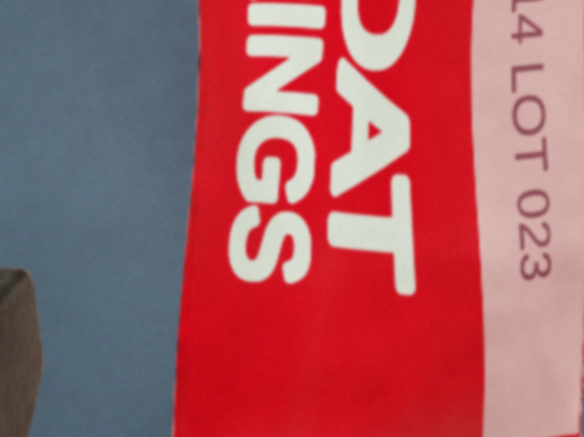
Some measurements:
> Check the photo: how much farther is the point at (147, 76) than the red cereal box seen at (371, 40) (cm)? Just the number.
12.4
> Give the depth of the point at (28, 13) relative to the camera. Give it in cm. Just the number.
20.8
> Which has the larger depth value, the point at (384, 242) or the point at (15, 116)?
point at (15, 116)
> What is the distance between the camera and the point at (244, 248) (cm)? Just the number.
8.7
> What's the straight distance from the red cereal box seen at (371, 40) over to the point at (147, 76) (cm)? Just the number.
13.1
